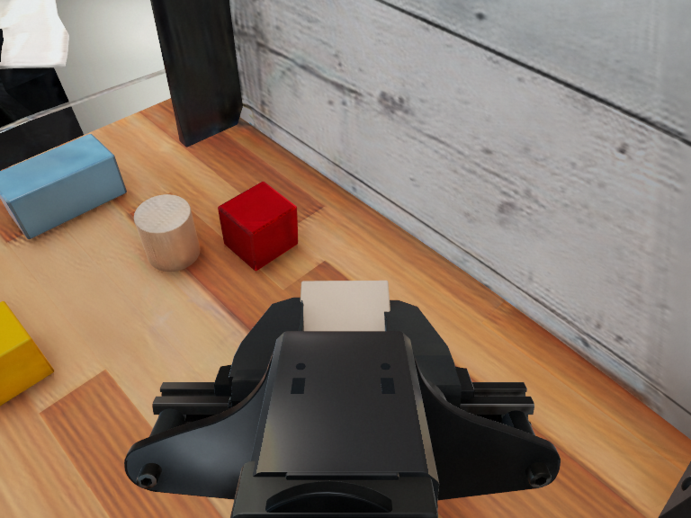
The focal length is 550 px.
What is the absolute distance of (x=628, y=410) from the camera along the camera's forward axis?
24.8 centimetres

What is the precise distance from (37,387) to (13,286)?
0.066 meters

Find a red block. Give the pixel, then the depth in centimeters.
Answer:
[254, 227], 27.6 centimeters

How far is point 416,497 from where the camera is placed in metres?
0.078

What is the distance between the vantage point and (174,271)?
11.48 inches

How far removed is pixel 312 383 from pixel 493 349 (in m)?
0.185

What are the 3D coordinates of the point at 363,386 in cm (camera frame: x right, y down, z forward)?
(0.3, 2.3, 10.0)

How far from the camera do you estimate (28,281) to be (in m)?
0.285

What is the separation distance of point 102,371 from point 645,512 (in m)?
0.240

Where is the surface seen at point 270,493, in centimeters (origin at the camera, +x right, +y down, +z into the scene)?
(-1.1, 3.4, 7.8)

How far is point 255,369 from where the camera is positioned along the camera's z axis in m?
0.142

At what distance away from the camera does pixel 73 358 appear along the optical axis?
25.6 centimetres

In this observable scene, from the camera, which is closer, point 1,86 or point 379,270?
point 379,270

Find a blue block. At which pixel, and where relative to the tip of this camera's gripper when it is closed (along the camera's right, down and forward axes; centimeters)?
(47, 191), offset (-16.0, -6.0, 10.5)

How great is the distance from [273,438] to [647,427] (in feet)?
0.714

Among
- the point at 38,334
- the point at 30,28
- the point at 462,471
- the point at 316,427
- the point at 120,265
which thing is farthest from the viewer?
the point at 30,28

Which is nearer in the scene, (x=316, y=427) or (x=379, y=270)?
(x=316, y=427)

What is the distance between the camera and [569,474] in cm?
22.7

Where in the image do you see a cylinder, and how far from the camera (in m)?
(160, 218), 0.276 m

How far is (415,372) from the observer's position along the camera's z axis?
0.348ft
